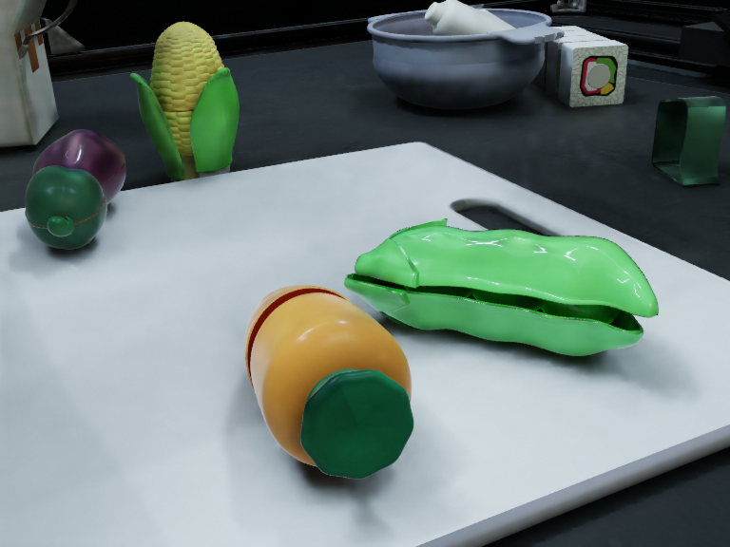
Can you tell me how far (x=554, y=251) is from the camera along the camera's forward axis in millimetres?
226

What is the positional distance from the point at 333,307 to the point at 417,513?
0.162 feet

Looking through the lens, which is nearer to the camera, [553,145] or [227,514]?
[227,514]

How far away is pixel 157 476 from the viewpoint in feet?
0.637

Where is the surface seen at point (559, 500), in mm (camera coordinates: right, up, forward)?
(43, -50, 181)

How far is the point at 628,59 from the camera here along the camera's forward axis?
68.0 cm

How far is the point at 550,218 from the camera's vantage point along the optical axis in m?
0.339

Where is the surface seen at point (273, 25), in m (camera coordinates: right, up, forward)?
(-0.089, 0.241, 0.797)

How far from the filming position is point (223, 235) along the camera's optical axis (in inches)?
13.21

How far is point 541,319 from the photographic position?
0.225 metres

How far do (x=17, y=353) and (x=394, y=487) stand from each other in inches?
5.23

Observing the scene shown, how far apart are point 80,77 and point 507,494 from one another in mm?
617

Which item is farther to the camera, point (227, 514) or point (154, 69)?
point (154, 69)

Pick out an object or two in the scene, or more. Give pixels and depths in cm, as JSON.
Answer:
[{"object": "green pea pod", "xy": [575, 336], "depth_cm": 22.4}, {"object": "dark green ring", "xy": [700, 136], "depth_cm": 38.0}, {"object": "white block", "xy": [606, 74], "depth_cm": 52.9}, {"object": "purple eggplant", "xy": [95, 175], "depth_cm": 34.0}, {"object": "grey-blue pot", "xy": [502, 76], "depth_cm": 50.5}, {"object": "orange carrot", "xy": [344, 362], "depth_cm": 17.8}]

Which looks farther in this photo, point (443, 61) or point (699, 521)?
point (443, 61)

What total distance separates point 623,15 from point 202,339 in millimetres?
776

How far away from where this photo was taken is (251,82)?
2.140 ft

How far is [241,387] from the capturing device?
0.750ft
